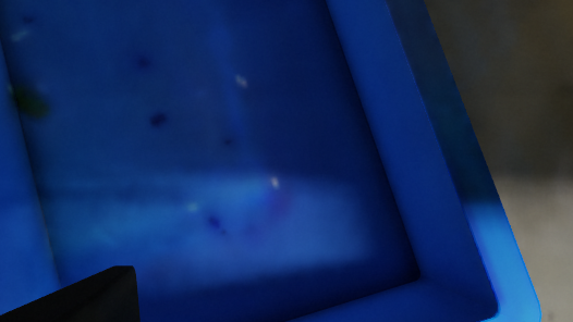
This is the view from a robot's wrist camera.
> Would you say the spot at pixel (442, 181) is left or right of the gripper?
right
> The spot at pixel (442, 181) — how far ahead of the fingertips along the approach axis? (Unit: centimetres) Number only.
5.5
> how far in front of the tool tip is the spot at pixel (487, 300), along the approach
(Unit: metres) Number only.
0.041
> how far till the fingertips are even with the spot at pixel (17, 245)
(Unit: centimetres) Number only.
7.9
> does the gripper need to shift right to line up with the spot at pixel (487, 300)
yes
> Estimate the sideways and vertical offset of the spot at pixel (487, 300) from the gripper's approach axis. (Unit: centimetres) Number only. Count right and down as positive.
3.8, 2.8
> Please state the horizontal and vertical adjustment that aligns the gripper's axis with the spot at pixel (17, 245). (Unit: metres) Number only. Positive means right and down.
-0.086, 0.035
